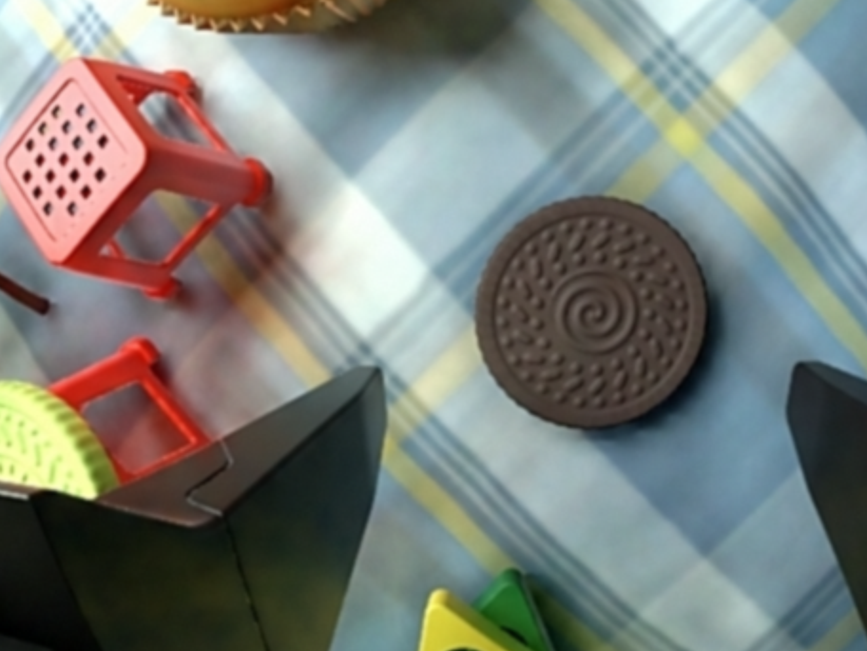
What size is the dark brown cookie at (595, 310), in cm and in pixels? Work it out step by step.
Actual size ≈ 4.5 cm
Edge pixels: (483, 358), (699, 266)
Apparent size = √((699 − 483)² + (358 − 266)²) = 235 px
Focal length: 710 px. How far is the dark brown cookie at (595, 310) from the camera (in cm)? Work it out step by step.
Distance from the camera = focal length × actual size ÷ apparent size = 710 × 4.5 ÷ 235 = 13.6 cm
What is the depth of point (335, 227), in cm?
14.3
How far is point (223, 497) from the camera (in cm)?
6.1
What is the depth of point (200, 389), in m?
0.144
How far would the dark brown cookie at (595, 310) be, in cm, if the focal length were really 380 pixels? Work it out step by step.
Distance from the camera = focal length × actual size ÷ apparent size = 380 × 4.5 ÷ 235 = 7.3 cm
